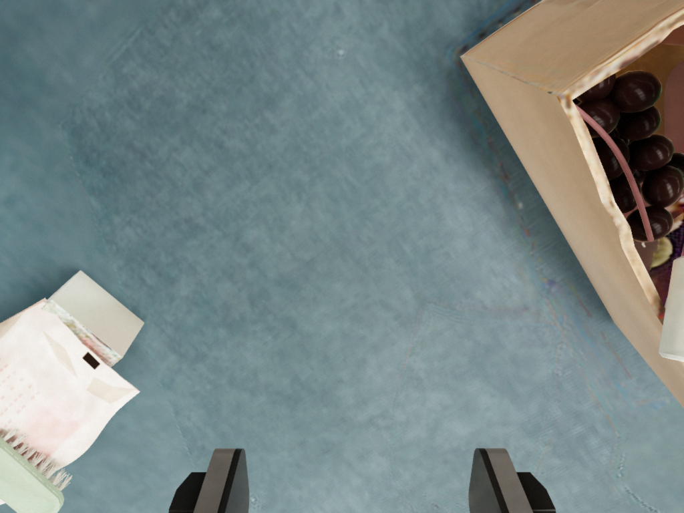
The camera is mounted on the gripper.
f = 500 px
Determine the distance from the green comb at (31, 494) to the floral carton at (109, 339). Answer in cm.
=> 11.1 cm
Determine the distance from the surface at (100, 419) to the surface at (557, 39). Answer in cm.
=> 34.6 cm
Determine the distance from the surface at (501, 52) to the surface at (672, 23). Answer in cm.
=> 9.9 cm
